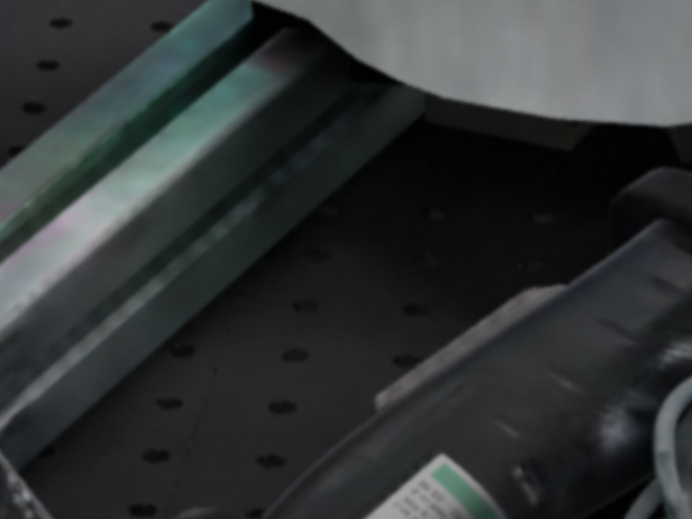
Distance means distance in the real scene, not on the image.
The distance of the point at (42, 314) from the point at (371, 209) is about 0.15 meters.
The vector from the point at (414, 40) to the point at (585, 150) has a length of 0.11 meters.
From the viewpoint of this photo, the point at (414, 40) is 1.52 meters away.
The range from the camera to the point at (496, 434) is 1.41 meters.
The segment joining the point at (312, 154) and the point at (496, 434) has a length of 0.18 meters.
The depth of the point at (382, 101) is 1.61 meters.
